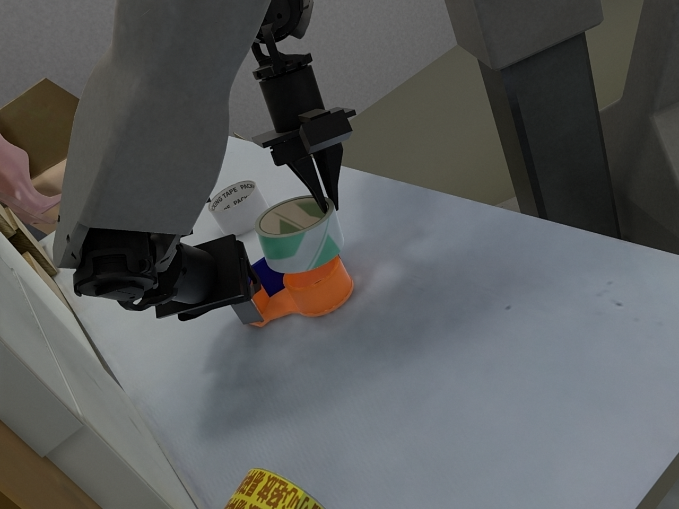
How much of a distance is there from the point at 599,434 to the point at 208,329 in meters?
0.471

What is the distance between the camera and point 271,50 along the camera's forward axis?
0.569m

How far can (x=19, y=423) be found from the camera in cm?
32.9

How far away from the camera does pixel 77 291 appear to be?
0.494m

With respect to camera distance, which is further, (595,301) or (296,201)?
(296,201)

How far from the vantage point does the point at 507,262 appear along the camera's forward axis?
0.627 meters

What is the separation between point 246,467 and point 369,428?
119 millimetres

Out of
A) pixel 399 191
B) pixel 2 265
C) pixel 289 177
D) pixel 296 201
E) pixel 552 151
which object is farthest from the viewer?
pixel 289 177

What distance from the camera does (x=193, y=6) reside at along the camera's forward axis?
39.1cm

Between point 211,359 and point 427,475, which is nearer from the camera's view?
point 427,475

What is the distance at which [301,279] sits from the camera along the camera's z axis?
2.367 feet

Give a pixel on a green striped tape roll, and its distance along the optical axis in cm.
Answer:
(297, 228), 71.2 cm

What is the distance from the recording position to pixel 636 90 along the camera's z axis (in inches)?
36.84

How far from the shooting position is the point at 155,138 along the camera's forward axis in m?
0.429

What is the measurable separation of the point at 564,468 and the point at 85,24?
208.6cm

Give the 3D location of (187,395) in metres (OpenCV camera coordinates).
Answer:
(-0.167, 0.155, 0.664)

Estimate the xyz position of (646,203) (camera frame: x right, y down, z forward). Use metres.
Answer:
(0.477, -0.079, 0.938)

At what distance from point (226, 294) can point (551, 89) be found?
546mm
